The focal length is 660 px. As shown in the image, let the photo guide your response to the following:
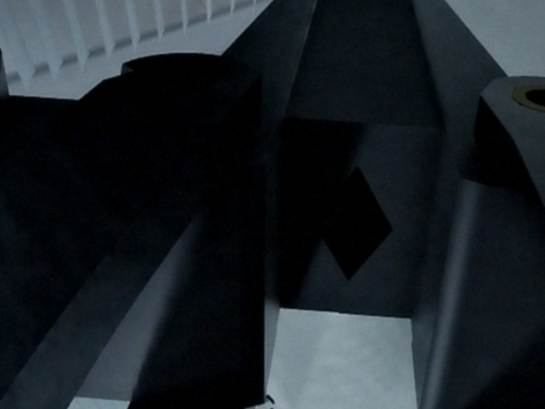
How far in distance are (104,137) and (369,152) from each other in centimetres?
2.7

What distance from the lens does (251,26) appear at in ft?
0.260

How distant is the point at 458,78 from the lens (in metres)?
0.065

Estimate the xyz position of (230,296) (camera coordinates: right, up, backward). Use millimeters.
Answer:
(-3, -7, -51)

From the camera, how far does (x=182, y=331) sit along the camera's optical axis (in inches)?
2.10

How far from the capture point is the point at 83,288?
0.086ft

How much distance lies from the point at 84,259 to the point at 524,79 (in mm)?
37

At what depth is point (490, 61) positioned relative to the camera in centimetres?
7.0

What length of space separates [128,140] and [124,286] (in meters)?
0.011

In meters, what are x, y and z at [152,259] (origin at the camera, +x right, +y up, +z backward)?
(-0.006, -0.003, -0.033)

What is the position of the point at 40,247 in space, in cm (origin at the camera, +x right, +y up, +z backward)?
(-1.0, -0.2, -2.8)

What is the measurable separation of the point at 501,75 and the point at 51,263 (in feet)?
0.173

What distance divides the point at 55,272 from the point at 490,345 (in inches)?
1.42

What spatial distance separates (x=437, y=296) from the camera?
0.166 ft

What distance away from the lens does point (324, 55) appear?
0.073 metres

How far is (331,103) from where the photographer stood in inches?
2.37

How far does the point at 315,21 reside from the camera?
3.39 inches
